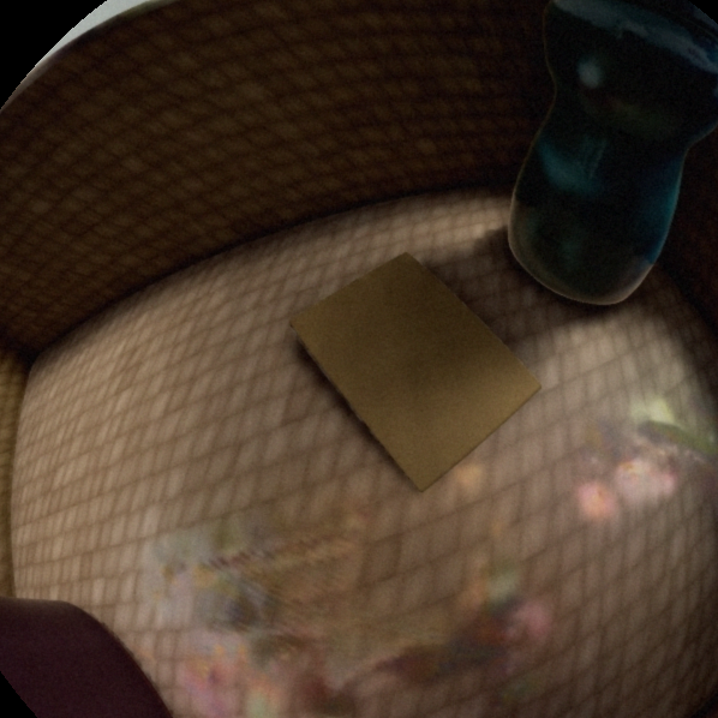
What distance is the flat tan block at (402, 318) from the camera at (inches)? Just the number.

4.0

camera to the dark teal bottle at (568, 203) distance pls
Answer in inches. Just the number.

3.1

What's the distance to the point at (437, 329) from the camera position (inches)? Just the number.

3.9

